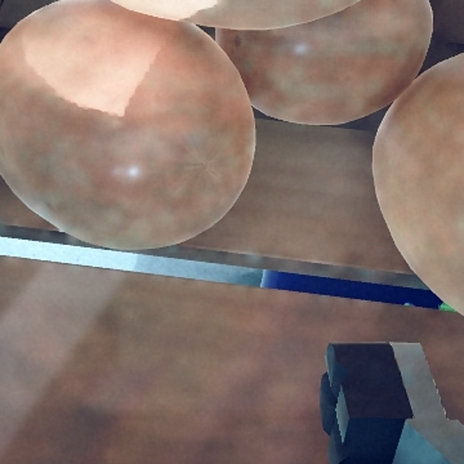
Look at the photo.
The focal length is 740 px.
- What's the distance from the claw tips to the spot at pixel (300, 31)? Measure in millimeters.
- 75 mm.
- Does reaching the brown oval food at pixel (74, 98) mean moving the hand left or right?
- Left.
- The brown oval food at pixel (74, 98): how far in front of the fingers, along the direction the hand points? Measure in millimeters.
- 36 mm.
- Should the TCP slide left or right to align with the spot at pixel (458, 293)?
- Right.
- What's the range from the camera to the spot at pixel (458, 293)? Measure in millimeters.
- 140 mm.
- Camera view: the spot at pixel (29, 58) left or right of the gripper?
- Left.
- In this picture, how far from the camera is the spot at pixel (29, 58)? Measure in millimeters.
- 147 mm.
